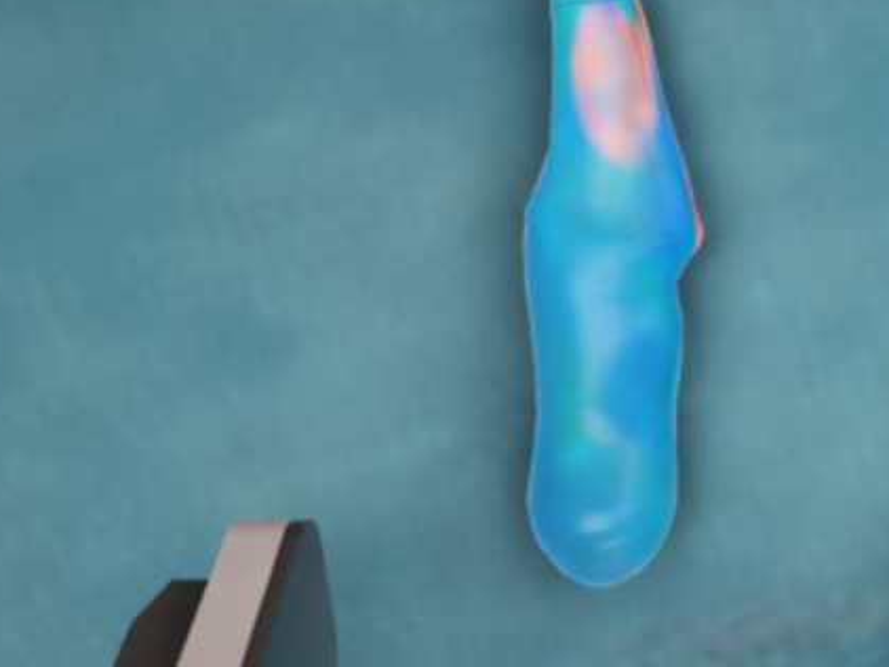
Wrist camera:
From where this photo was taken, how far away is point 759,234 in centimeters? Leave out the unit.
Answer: 18.7
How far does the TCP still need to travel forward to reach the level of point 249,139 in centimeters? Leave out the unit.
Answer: 7.3
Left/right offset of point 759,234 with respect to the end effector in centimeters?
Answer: 1.7 to the right
